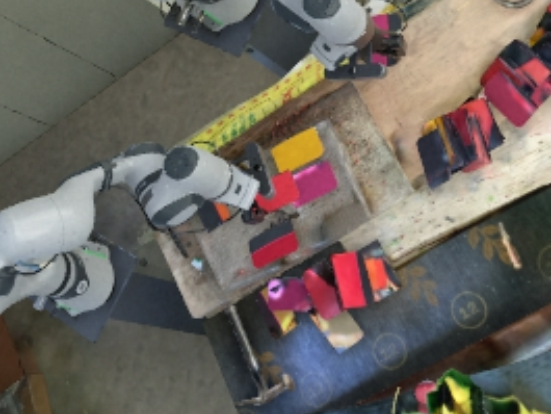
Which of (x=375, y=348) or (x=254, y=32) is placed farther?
(x=254, y=32)

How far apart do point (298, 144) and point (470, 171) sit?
0.37 meters

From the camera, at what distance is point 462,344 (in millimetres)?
2216

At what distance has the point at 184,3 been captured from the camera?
258.3 centimetres

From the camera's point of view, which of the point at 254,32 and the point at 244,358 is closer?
the point at 244,358

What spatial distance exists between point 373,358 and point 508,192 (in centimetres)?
44.0

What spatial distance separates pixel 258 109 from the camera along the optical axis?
256.9cm

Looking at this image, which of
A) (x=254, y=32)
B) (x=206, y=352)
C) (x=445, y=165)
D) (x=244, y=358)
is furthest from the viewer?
(x=206, y=352)

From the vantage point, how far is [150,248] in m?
3.42

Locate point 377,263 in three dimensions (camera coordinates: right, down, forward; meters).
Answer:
(0.211, 0.118, 2.294)

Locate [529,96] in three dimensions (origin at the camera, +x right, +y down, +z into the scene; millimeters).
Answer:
(501, -221, 2208)

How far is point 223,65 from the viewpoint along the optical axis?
136.27 inches

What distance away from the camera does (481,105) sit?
7.425ft

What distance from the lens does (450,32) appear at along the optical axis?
2345mm

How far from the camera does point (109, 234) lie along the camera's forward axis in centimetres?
348.6

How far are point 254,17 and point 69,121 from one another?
4.274 feet

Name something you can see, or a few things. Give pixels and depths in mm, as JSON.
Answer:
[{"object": "grey slab", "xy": [267, 132], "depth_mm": 2463}, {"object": "grey board", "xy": [319, 221], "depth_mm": 2341}, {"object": "flat leather panel", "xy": [315, 281], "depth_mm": 2327}]

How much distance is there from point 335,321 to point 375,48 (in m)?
0.59
